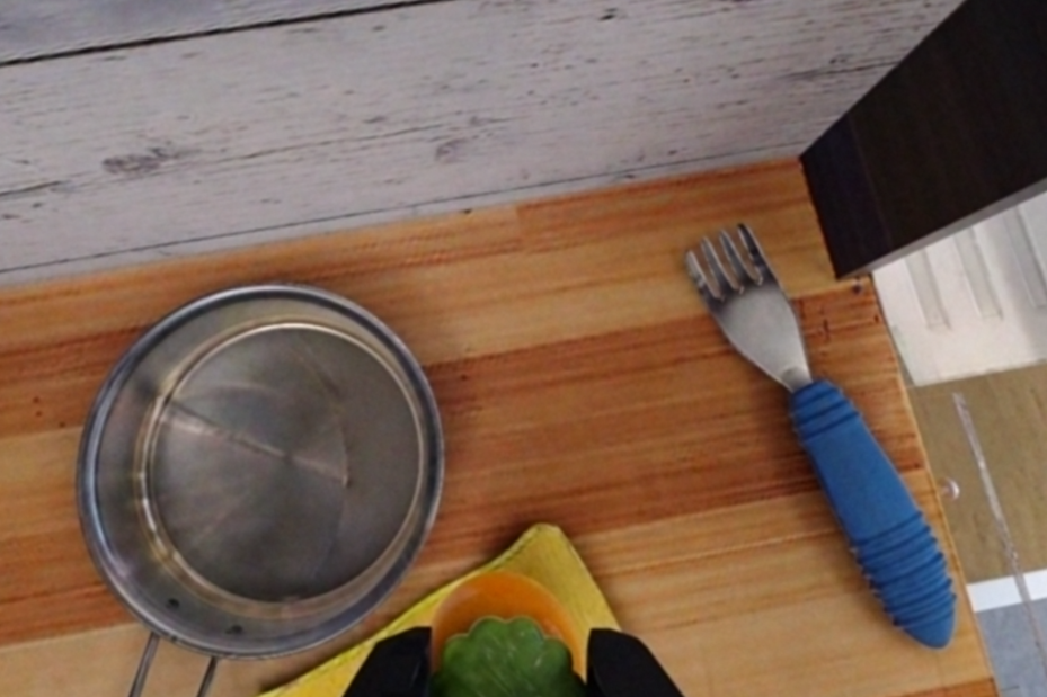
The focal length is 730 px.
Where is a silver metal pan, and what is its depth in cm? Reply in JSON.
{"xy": [286, 530], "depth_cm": 22.5}
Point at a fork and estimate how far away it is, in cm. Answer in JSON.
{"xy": [921, 581], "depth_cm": 21.0}
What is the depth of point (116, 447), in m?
0.214
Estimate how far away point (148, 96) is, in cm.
14.8
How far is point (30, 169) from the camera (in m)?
0.170
